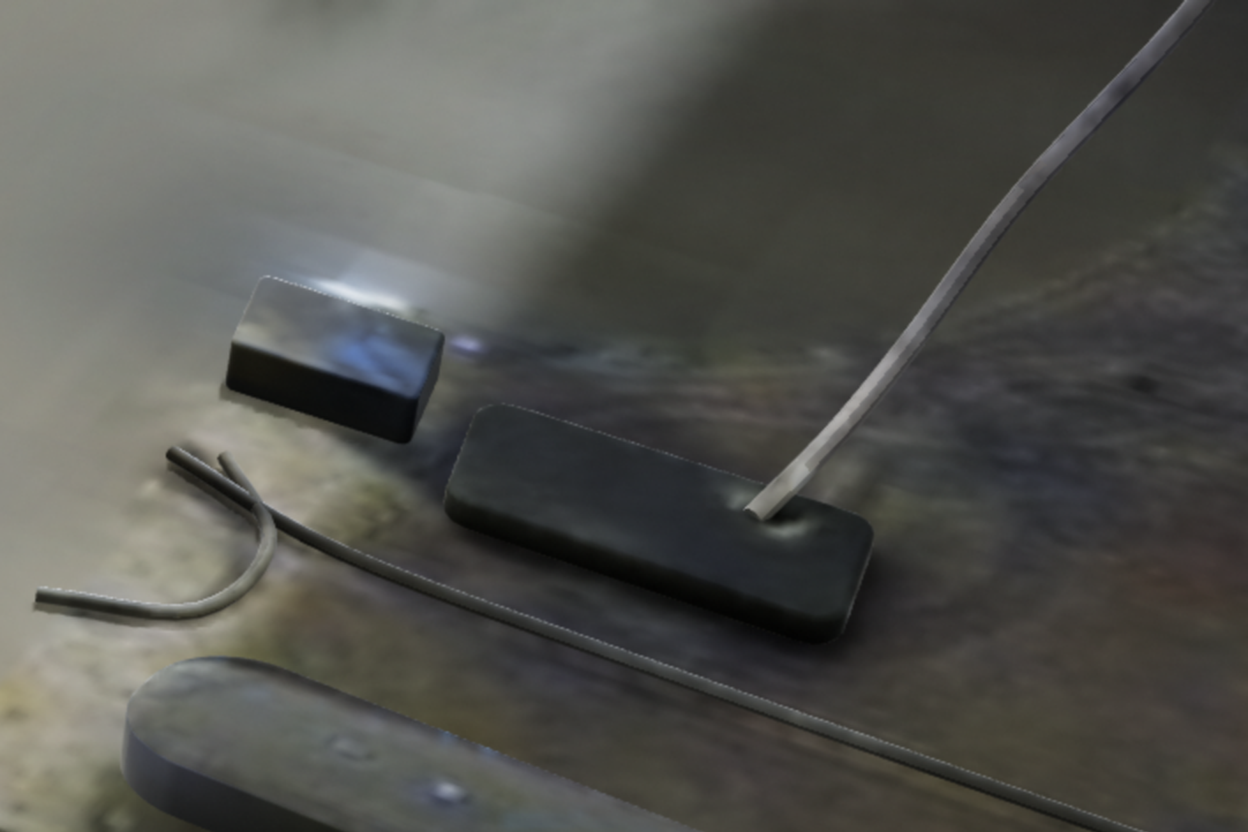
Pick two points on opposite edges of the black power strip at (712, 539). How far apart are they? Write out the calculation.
Real size: about 14.8 cm
Endpoints: (458, 454), (859, 588)
Size in pixels = sqrt((859 - 458)^2 + (588 - 454)^2) = 423 px
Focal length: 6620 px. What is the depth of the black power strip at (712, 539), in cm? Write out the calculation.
Depth = focal length * real size / size in pixels = 6620 * 14.8 / 423 = 231.6 cm
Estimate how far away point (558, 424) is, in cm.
231.9
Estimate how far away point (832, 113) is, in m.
2.58
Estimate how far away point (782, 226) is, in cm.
249.3
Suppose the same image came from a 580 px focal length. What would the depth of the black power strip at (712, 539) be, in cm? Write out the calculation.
Depth = focal length * real size / size in pixels = 580 * 14.8 / 423 = 20.3 cm
